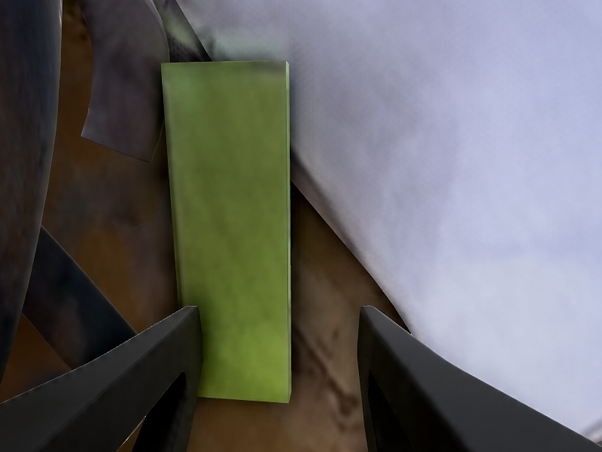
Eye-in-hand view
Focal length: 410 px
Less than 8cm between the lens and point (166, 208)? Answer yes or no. no
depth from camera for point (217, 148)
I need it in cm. 8.5cm
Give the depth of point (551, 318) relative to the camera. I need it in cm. 8.9cm
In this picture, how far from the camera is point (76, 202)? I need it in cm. 9.8cm
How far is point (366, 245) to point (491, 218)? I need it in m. 0.027m
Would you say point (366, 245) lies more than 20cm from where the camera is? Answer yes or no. no
